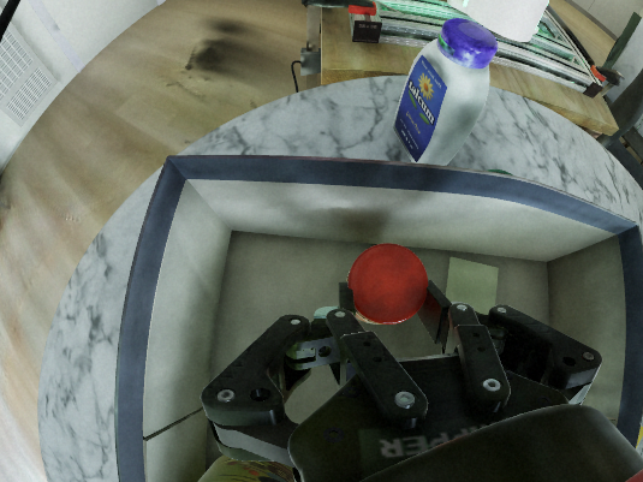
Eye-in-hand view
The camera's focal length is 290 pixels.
Operator: How big is the depth gap between the white bottle located at column 446, row 87 and the surface at column 153, row 368? Reply in plain English.
Robot: Seen from the camera, the white bottle located at column 446, row 87 lies further off than the surface at column 153, row 368 by about 3.5 cm.
Operator: Compare the depth of the surface at column 466, row 291 and the chair located at column 632, row 138. Which is farther? Reply in plain English.
Robot: Comparing how far the surface at column 466, row 291 and the chair located at column 632, row 138 are from the camera, the farther is the chair located at column 632, row 138.
Operator: Tell me how far into the scene the surface at column 79, row 320 sits, measured from the camera. Reply in plain English.
Robot: From the look of it, the surface at column 79, row 320 is 21.3 cm from the camera.
Operator: In terms of depth, which comes first from the camera: the surface at column 359, row 13 or the surface at column 403, row 134? Reply in plain English.
Robot: The nearer to the camera, of the surface at column 359, row 13 and the surface at column 403, row 134, is the surface at column 403, row 134.
Operator: For this image, is the surface at column 551, row 102 less than 80 cm away from the camera? Yes or no?
Robot: yes
